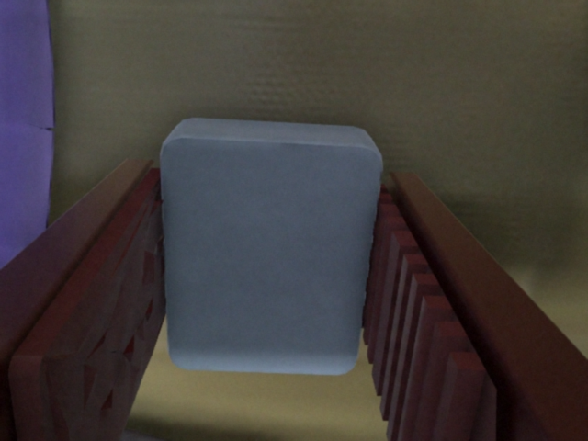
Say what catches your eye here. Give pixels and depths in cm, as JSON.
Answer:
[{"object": "gray eraser", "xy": [302, 187], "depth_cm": 6.7}]

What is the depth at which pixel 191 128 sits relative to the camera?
0.068 m

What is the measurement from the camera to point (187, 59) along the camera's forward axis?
0.280 feet

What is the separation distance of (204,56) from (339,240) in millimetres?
38

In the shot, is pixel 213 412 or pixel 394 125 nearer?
pixel 394 125

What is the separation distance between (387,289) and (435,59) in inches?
1.74

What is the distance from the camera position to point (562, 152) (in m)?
0.093

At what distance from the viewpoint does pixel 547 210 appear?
0.319ft

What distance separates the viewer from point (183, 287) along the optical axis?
0.072 metres

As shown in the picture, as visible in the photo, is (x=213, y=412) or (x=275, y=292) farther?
(x=213, y=412)

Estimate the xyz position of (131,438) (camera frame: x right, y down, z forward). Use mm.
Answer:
(-34, 45, 111)

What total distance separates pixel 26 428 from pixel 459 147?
0.255 ft

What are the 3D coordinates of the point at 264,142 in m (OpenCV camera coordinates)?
(-0.004, -0.009, 0.065)

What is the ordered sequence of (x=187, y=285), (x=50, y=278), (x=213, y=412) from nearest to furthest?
(x=50, y=278) < (x=187, y=285) < (x=213, y=412)

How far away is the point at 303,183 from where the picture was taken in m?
0.067

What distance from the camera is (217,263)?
71 mm

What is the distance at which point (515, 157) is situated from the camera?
9.3 centimetres

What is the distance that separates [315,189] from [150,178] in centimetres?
2.2
